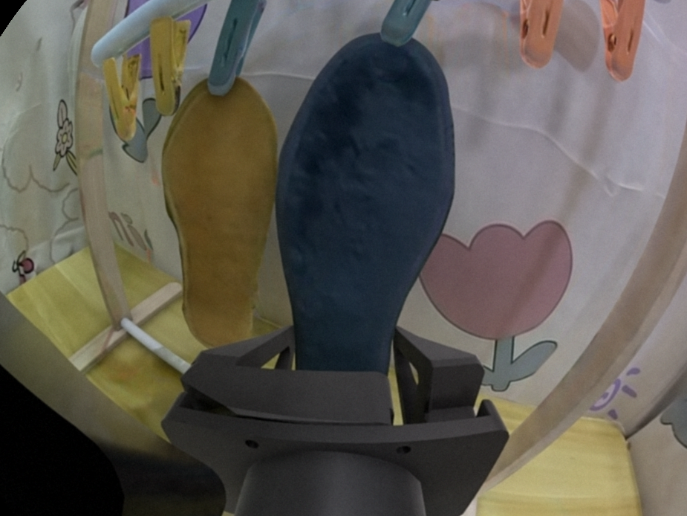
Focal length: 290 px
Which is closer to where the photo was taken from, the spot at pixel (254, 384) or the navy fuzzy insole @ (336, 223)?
Closer: the spot at pixel (254, 384)
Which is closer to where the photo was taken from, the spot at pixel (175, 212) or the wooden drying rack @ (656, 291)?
Closer: the wooden drying rack @ (656, 291)
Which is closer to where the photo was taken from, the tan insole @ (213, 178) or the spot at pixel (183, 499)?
Closer: the spot at pixel (183, 499)
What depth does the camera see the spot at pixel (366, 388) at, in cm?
It's roughly 8.0 cm from the lens.
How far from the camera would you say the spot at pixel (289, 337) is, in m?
Depth: 0.156 m.
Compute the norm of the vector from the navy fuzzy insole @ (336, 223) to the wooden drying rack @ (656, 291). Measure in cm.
~16.1 cm
